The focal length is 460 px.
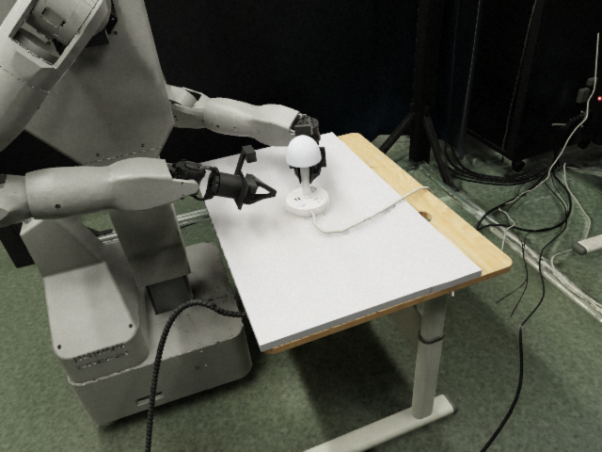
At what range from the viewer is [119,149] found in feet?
3.600

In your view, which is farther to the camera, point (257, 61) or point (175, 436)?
point (257, 61)

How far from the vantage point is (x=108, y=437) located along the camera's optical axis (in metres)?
1.391

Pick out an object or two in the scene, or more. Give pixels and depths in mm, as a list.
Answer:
- wrapped cable (182, 307): 1061 mm
- white table lamp (297, 206): 1192 mm

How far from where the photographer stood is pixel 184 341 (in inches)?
52.82

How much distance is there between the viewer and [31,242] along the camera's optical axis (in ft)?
3.931

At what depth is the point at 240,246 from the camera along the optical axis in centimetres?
112.5

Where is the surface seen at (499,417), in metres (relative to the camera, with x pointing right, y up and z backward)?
(0.576, -0.556, -1.343)

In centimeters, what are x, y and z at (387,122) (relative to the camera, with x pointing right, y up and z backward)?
(47.7, 57.1, -256.0)

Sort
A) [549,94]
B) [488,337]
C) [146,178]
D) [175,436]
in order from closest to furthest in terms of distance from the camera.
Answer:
[146,178]
[175,436]
[488,337]
[549,94]

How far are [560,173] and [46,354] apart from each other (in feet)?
8.144

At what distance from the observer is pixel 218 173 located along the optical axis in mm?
1052

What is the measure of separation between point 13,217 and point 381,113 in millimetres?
1984

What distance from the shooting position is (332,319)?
90.9 cm

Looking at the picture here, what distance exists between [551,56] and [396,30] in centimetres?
72.1

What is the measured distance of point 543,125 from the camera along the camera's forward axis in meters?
2.339

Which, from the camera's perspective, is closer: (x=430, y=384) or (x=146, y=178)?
(x=146, y=178)

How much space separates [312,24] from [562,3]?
3.545 feet
